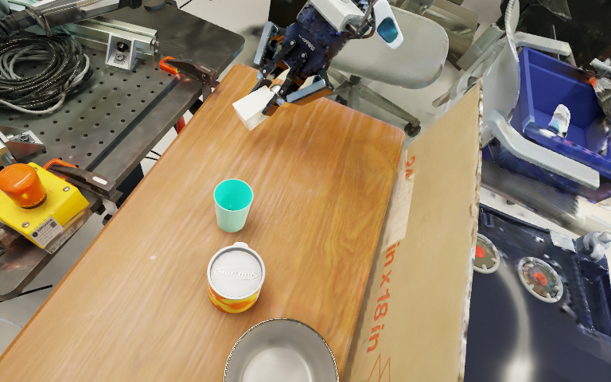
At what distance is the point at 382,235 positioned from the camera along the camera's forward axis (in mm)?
626

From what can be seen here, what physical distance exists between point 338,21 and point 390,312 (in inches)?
13.72

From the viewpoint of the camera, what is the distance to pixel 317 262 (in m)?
0.522

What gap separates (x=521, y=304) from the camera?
0.667 m

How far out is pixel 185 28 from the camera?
75.5 cm

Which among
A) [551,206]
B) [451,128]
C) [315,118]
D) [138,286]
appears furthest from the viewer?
[551,206]

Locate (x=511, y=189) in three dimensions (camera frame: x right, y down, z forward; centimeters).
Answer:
(59.0, -0.3, 108.5)

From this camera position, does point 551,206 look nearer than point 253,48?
Yes

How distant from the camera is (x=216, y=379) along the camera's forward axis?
16.49 inches

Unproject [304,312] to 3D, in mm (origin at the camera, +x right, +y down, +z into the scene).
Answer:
(-2, 153, 480)

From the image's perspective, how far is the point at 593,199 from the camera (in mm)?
1086

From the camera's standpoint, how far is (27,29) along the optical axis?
0.642 meters

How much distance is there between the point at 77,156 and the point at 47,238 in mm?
140

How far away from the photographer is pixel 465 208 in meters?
0.441

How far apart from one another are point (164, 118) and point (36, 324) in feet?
1.106

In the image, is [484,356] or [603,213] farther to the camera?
[603,213]

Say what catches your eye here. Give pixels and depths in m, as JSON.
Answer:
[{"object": "coiled cable", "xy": [25, 50], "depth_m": 0.592}, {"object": "black orange clamp", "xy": [208, 82], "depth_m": 0.645}, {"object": "block", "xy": [252, 118], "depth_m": 0.548}, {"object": "yellow emergency stop box", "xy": [45, 197], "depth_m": 0.439}, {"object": "green cup", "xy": [227, 193], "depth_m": 0.508}]

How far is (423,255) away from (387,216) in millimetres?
171
